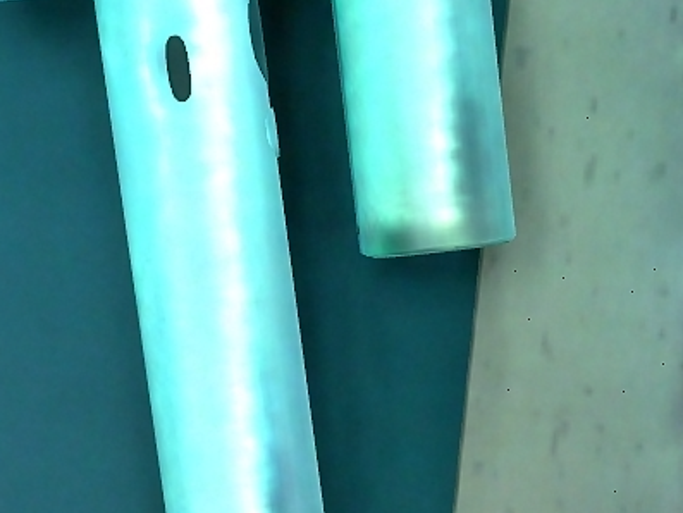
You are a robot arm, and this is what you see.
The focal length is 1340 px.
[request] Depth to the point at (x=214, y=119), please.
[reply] The distance from the camera to the point at (x=214, y=119) is 17.8 cm.
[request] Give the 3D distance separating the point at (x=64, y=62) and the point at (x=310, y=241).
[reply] The straight-line distance between the point at (x=64, y=62) and the point at (x=310, y=241) is 4.9 cm.
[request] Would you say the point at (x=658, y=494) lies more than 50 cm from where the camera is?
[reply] no
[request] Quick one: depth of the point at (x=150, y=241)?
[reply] The camera sees the point at (x=150, y=241) at a depth of 17.9 cm.
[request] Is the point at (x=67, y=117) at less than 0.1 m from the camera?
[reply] no
